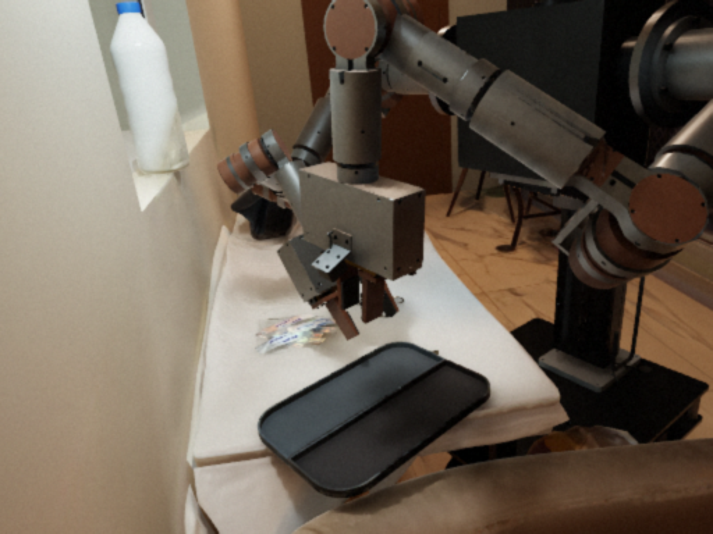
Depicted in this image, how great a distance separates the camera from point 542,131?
1.437 ft

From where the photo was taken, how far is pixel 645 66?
731 mm

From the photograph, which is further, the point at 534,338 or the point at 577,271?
the point at 534,338

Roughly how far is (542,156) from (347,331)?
381mm

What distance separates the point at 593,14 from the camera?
2.522 feet

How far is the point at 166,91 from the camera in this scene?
2.600 ft

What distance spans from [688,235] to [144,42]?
28.30 inches

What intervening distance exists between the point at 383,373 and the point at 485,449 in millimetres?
609

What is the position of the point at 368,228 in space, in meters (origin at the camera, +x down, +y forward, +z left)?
(-0.037, 0.513, -0.011)

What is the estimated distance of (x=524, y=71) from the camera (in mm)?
887

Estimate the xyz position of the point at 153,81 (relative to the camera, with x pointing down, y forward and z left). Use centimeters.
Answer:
(-27.1, 77.3, 29.5)

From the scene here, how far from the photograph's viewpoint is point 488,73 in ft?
1.494

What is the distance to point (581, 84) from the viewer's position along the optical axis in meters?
0.814

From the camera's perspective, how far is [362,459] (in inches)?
22.95

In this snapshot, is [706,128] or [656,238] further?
[706,128]

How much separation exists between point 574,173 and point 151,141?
61.7 centimetres

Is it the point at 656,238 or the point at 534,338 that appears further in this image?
the point at 534,338
